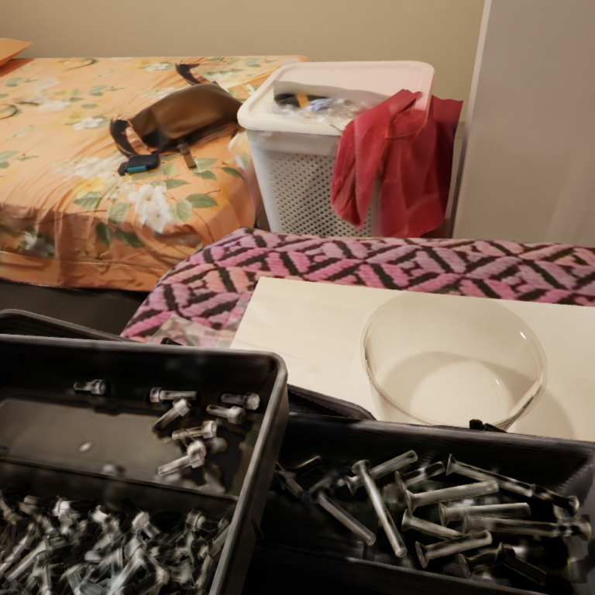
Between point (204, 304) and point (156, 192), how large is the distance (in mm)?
1049

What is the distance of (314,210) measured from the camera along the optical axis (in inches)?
44.42

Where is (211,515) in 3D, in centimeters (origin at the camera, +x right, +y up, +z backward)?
(-2.3, -6.0, -12.4)

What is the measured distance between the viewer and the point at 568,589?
5.48 inches

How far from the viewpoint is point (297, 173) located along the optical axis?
1.062m

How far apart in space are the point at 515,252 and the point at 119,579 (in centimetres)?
36.3

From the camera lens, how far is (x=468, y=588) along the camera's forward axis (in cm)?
12.4

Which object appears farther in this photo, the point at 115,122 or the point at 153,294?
the point at 115,122

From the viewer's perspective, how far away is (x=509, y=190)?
1.021m

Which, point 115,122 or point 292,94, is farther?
point 115,122

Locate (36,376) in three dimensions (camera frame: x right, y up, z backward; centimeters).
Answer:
(-10.8, -3.3, -18.6)

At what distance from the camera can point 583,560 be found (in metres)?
0.144

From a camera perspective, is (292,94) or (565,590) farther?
(292,94)

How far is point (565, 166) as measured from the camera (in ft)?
3.200

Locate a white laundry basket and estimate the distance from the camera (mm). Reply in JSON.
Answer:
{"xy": [304, 153], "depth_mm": 1015}

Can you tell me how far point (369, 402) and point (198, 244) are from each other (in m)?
1.055

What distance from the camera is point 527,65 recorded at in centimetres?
83.7

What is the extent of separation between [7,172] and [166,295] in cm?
143.9
